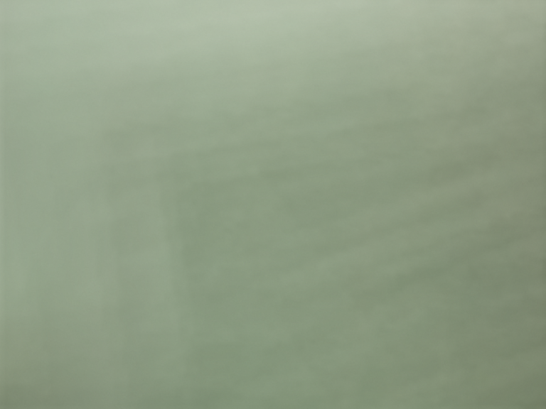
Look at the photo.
The depth at pixel 392,94 is 11.6cm.
The actual distance between pixel 512,49 and pixel 186,319 is close to 8.8cm.
Between pixel 392,94 and pixel 147,198, the distance is 5.5cm.
The 3D distance between pixel 121,375 and pixel 273,97 comes to 6.2cm.
